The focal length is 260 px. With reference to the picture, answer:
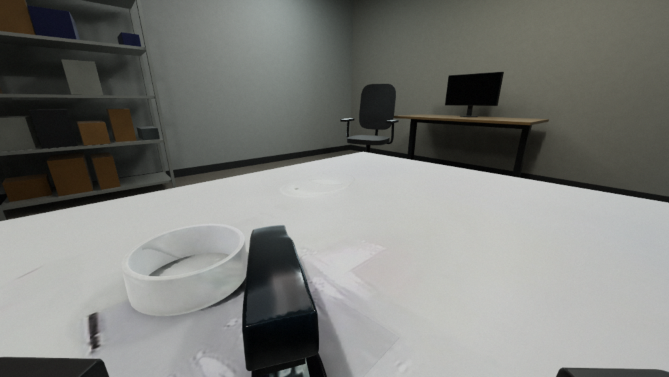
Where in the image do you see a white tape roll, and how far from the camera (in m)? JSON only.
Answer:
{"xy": [185, 289], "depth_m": 0.201}

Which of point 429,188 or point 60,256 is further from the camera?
point 429,188

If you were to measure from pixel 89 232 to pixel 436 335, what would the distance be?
1.345 feet

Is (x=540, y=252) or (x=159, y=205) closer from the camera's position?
(x=540, y=252)

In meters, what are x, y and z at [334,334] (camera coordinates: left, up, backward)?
(0.000, -0.103, -0.188)

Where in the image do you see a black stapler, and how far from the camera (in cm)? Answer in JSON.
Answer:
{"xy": [268, 303], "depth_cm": 13.2}

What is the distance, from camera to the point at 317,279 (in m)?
0.247

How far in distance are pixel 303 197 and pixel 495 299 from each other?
1.025 feet

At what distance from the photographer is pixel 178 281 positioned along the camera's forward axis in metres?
0.197

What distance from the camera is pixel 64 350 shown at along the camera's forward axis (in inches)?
6.92

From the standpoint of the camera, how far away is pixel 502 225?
0.356 m

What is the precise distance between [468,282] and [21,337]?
347mm

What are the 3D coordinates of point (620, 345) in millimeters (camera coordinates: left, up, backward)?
(-195, -107, -181)

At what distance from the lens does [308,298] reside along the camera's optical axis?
136 mm

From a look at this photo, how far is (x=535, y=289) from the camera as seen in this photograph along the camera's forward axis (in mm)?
234

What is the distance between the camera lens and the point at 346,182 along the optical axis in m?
0.541

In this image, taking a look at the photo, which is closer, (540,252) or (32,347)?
(32,347)

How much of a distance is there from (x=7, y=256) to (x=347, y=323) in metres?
0.368

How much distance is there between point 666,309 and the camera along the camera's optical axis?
0.212m
